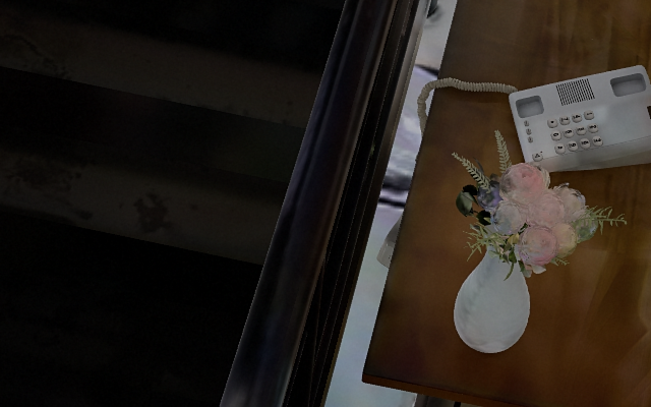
Along the camera's viewing axis, the coiled handset cord at (426,94) is 3.7 metres out.
Along the camera's viewing axis, pixel (473,172) is 3.2 metres out.
Pixel (517,220) has a depth from the camera of 3.1 metres.
A string stretched from the coiled handset cord at (426,94) to the flower bouquet at (506,198) would measure 0.6 metres.
The distance from the camera to pixel (605,84) is 3.7 metres.
Judging by eye, the flower bouquet at (506,198) is 3.2 metres from the camera.
From where the picture was taken, pixel (508,263) is about 3.2 metres away.
